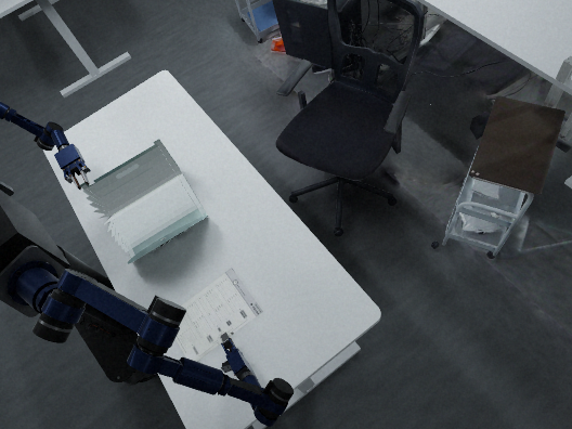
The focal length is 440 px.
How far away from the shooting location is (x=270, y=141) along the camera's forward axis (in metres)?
2.874

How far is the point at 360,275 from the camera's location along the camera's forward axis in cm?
231.8

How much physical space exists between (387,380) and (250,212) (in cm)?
105.2

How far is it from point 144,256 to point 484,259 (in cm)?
165.8

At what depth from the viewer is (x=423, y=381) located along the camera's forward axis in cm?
201.7

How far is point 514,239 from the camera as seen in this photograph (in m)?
2.260

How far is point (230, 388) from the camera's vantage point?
1066 mm

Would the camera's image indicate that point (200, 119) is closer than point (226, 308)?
No

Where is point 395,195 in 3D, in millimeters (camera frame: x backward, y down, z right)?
(-2510, -109, 631)

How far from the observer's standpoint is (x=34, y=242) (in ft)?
4.151

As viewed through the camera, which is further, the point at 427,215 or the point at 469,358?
the point at 427,215

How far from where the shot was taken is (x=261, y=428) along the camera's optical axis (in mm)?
2018

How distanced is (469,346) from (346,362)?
0.582 metres

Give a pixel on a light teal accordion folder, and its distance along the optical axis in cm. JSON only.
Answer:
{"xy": [155, 212], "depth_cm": 166.5}

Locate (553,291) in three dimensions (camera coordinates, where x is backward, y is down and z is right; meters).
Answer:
(-2.103, 0.372, 1.281)

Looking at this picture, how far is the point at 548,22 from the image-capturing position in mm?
1890

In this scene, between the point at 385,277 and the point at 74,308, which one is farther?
the point at 385,277

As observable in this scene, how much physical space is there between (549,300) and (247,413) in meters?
1.574
